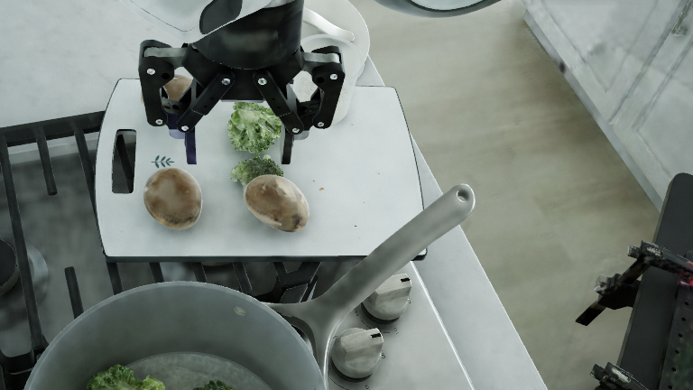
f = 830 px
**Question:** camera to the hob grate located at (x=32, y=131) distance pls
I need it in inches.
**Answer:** 31.4

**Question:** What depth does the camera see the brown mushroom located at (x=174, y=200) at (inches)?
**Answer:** 28.0

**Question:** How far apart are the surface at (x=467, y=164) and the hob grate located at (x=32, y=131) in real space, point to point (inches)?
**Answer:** 59.5

